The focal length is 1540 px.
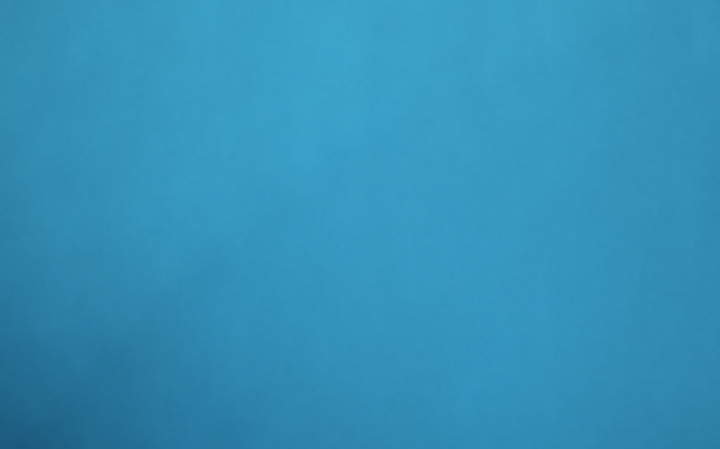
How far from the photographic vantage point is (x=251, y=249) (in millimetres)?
104

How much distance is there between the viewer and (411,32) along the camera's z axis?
0.101 meters

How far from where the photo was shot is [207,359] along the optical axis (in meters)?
0.105

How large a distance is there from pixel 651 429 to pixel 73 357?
4.1cm

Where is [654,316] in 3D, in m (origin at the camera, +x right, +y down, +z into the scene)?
(0.020, 0.006, 0.106)

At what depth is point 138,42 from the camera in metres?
0.094

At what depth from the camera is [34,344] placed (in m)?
0.095

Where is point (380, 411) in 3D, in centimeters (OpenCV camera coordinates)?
(0.2, 1.4, 11.2)

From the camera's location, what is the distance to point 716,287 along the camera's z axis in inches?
4.07

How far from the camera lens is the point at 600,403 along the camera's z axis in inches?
4.35

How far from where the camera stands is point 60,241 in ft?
0.310

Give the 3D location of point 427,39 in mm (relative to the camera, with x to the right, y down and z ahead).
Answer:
(4, -12, 101)

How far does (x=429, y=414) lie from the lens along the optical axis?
0.370 feet
